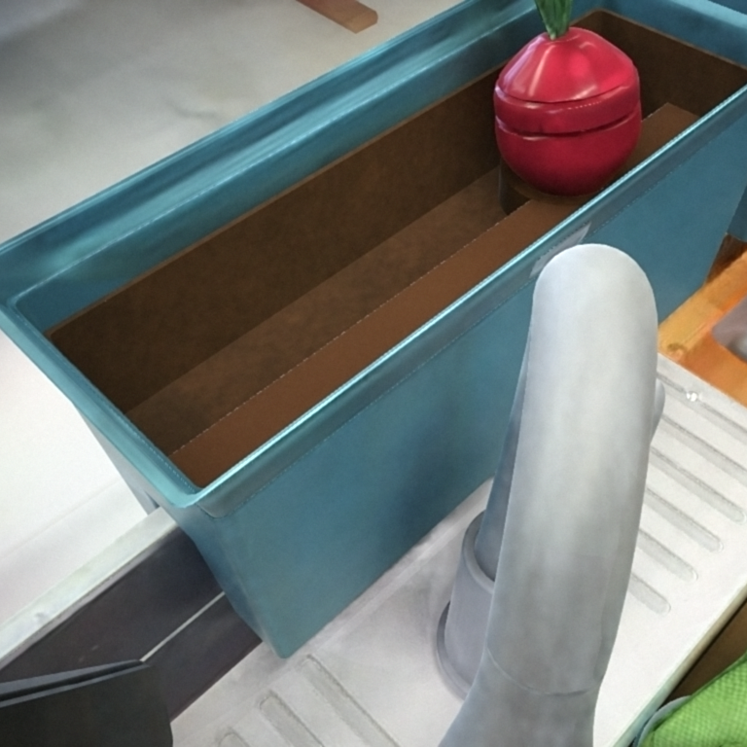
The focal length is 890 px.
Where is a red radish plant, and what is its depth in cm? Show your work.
Location: (576, 137)
Edge pixels: (502, 71), (640, 135)
Size in the image = sqrt((640 - 502)**2 + (135 - 71)**2) = 152 px
True size ~ 5.0 cm
Distance = focal length * true size / size in the image = 890 * 5.0 / 152 = 29.3 cm
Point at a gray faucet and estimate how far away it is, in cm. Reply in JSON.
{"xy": [592, 450], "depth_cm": 12.6}
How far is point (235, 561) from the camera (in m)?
0.21
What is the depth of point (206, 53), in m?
1.66
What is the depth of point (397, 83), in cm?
29.2
